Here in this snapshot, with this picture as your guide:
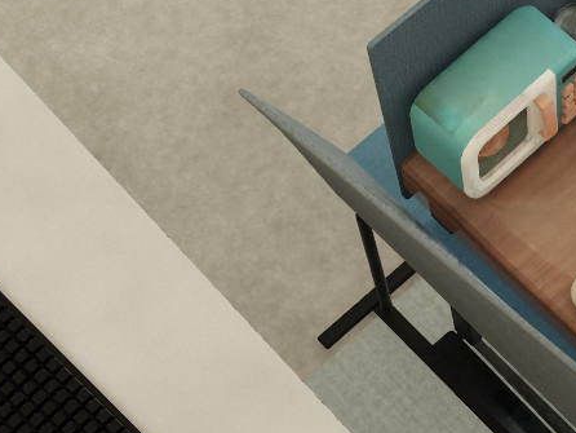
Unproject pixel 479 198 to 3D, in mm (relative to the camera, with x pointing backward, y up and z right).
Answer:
(-1963, 23, 246)

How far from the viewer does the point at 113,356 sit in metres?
1.892

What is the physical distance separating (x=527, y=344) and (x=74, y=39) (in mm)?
1446

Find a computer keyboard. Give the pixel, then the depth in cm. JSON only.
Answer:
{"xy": [8, 370], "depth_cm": 188.6}

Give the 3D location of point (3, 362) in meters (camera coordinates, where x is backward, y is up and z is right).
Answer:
(-1.894, -0.175, -0.342)

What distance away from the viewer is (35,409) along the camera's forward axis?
73.27 inches

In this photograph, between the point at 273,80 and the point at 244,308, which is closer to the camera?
the point at 244,308

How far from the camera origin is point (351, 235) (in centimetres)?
270.8

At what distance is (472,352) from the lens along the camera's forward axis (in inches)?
101.08

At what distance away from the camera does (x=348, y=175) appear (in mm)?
1853

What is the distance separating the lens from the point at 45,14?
9.942 feet

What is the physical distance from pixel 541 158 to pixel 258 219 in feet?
2.862

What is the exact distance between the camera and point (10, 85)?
2.091 m

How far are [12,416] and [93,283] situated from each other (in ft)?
0.629

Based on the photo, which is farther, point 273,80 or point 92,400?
point 273,80

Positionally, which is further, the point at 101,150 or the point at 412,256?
the point at 101,150

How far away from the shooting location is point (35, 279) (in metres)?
1.956

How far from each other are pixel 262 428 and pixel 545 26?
600mm
